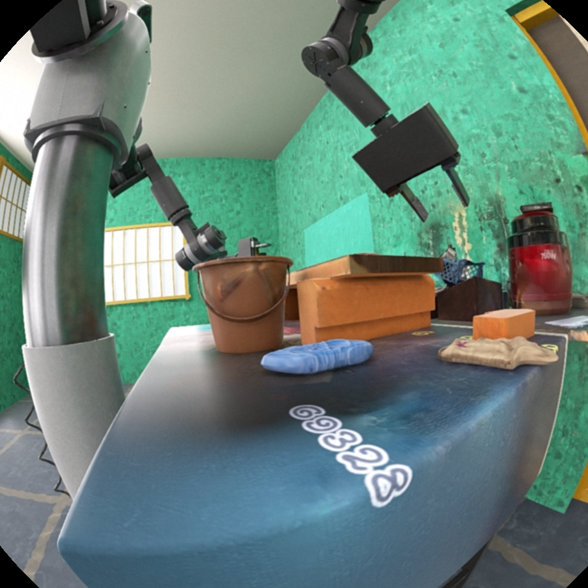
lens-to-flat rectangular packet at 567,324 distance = 31.5 centimetres
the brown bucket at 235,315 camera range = 39.2 centimetres
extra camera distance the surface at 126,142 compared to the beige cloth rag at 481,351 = 15.7 centimetres
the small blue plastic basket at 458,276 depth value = 58.5 centimetres
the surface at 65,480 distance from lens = 24.7 centimetres
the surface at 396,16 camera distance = 95.4 centimetres
